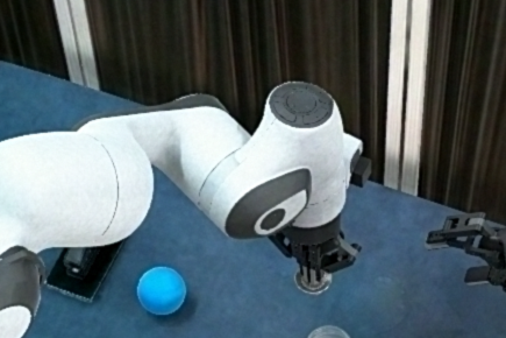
Q1. Judging by the image, how wide do you think the blue ball at pixel (159,300) is?
A1. 0.2 ft

